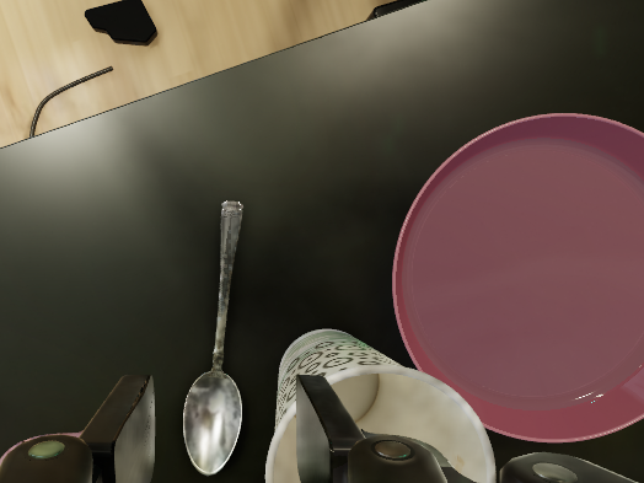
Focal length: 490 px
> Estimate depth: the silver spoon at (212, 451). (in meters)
0.291
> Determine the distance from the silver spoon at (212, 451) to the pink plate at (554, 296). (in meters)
0.226
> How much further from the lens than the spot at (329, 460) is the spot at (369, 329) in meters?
0.238
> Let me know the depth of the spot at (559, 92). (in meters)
0.327
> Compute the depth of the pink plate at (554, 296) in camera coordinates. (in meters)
0.330
